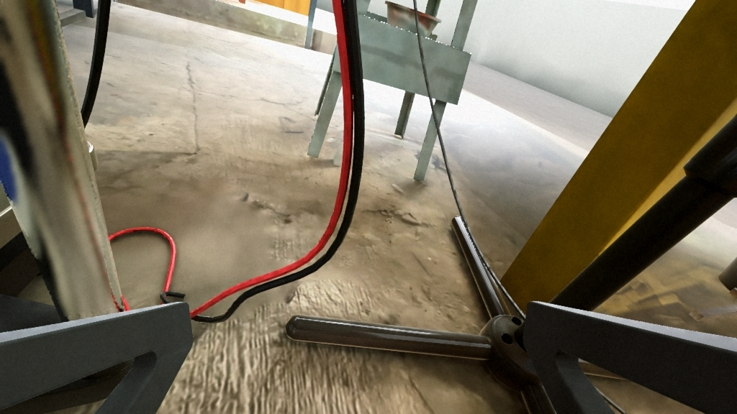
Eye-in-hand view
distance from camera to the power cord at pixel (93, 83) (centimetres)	21.4
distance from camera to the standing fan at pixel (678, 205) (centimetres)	27.5
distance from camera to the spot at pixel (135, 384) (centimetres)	6.9
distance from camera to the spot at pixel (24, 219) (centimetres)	15.5
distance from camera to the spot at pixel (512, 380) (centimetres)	39.5
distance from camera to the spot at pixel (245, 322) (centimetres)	38.7
